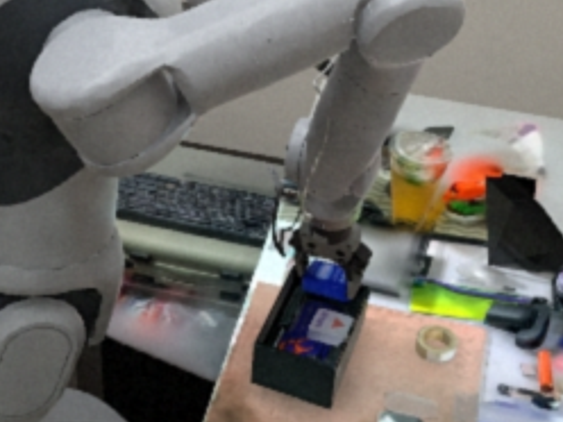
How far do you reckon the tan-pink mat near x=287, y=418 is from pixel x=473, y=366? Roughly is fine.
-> 0.3 meters.
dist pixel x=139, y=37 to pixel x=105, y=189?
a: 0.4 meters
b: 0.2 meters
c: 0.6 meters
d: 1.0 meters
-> a
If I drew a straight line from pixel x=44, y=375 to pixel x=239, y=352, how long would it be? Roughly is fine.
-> 0.3 meters.
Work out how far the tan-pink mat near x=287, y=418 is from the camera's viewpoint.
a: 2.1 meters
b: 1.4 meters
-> b
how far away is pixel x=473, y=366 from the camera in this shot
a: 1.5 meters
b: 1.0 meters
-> a
